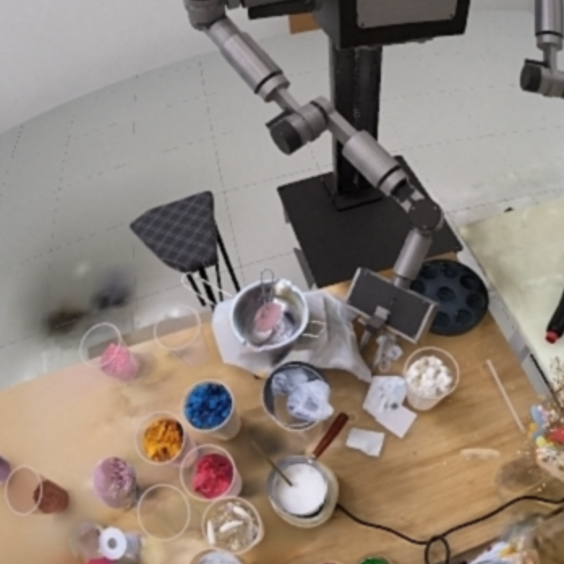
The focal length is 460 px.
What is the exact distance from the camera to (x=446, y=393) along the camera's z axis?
2.353 feet

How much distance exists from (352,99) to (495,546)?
1.193m

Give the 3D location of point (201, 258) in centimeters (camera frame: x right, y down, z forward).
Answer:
(-21.9, -6.5, 123.4)

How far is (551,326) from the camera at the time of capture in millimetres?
706

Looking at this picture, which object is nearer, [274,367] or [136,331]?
[274,367]

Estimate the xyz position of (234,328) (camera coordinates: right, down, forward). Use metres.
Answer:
(-0.079, 0.075, 0.747)

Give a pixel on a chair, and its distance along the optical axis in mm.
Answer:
[175, 234], 1298 mm

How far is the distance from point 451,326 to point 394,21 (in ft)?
2.064

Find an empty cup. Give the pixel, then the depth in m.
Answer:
[170, 522], 0.734 m

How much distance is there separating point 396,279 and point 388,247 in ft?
2.195

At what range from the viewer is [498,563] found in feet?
1.734

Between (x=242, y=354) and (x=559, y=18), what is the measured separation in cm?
93.9

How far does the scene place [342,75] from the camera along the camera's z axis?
3.910 feet

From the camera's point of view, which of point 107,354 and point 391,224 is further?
point 391,224

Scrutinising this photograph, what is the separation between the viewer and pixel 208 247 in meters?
1.252

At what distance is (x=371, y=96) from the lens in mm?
1253

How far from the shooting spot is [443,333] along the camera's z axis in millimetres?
866

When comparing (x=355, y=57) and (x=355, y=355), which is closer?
(x=355, y=355)

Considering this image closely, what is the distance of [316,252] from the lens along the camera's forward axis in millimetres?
1466
